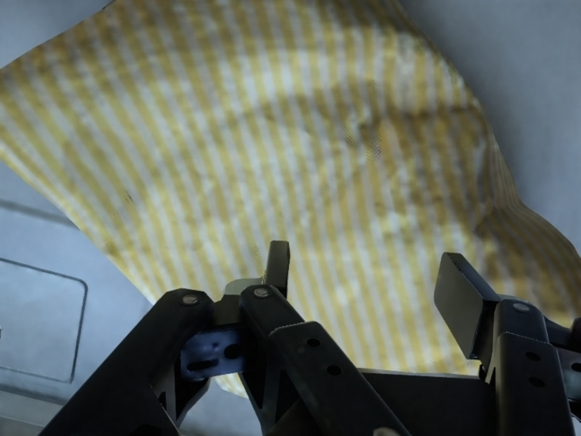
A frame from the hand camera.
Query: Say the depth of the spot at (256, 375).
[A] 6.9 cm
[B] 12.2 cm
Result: B
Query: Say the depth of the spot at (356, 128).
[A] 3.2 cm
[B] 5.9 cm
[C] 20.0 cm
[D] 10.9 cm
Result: C
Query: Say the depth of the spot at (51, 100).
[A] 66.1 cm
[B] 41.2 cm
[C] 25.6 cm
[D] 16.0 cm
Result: D
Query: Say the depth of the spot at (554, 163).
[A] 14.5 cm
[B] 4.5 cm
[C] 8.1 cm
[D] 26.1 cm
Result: D
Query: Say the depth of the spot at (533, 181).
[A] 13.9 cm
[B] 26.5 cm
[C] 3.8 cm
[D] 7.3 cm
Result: B
